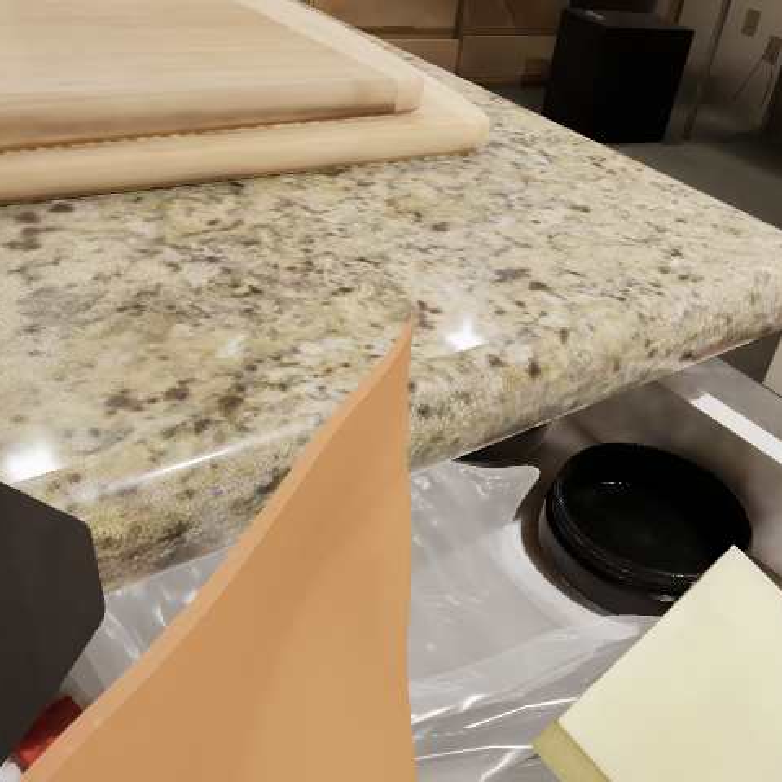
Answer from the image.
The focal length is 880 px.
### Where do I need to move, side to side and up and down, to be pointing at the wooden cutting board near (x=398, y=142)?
38 millimeters left and 6 millimeters up

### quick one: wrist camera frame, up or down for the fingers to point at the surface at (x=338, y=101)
up

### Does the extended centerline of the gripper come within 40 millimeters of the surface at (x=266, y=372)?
no

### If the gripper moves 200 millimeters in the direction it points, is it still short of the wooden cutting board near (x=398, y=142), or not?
yes

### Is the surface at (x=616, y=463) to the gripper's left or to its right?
right

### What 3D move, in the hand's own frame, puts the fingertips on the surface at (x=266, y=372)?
60 millimeters left, 38 millimeters down and 161 millimeters forward

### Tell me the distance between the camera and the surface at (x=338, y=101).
around 404 millimeters

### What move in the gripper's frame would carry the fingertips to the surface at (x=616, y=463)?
68 millimeters right, 144 millimeters down and 312 millimeters forward

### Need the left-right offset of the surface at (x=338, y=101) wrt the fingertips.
64 millimeters left

